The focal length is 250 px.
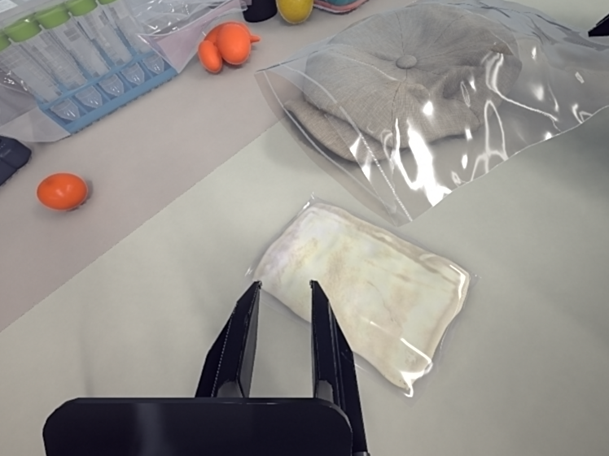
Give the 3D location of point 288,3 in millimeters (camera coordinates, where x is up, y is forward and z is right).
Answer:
(380, 409, -28)

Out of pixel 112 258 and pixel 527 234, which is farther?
pixel 112 258

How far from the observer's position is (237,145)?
0.301 m

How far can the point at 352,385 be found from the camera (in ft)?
0.297

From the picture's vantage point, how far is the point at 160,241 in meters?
0.246

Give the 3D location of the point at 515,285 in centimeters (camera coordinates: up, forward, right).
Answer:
(-4.0, 18.3, 15.1)

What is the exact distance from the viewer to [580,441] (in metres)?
0.141

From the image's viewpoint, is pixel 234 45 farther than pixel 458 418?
Yes

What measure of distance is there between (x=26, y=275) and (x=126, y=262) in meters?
0.110

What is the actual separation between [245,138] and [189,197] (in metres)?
0.100

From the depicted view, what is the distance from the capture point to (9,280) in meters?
0.248

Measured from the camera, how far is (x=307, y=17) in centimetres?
43.8

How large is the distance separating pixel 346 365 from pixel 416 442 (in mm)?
103

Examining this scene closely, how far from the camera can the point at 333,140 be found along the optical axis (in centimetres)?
24.2

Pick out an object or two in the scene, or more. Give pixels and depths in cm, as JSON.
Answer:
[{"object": "small orange ball", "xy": [49, 192], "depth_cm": 25.9}, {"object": "clear plastic bag", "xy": [478, 92], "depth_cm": 23.4}]

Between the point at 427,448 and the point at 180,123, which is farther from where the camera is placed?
the point at 180,123

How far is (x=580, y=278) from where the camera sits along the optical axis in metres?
0.180

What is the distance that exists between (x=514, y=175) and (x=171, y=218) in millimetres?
333
